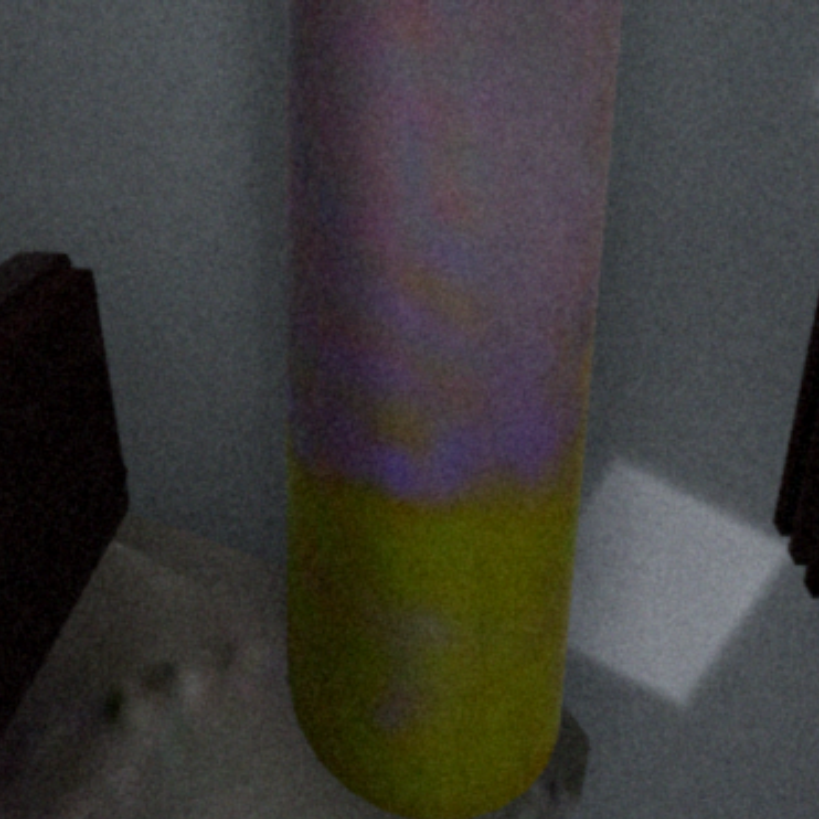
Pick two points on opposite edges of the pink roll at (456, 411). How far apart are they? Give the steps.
Actual size ≈ 2.9 cm
Edges: (284, 411), (587, 411)
Size in the image = 587 - 284 = 303 px
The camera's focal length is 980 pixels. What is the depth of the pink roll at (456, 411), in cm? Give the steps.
Depth = focal length × actual size / size in the image = 980 × 2.9 / 303 = 9.4 cm
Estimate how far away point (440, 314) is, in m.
0.084
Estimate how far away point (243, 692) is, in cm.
10.5
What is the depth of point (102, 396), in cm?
7.4
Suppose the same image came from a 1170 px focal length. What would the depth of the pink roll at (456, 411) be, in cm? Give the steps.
Depth = focal length × actual size / size in the image = 1170 × 2.9 / 303 = 11.2 cm
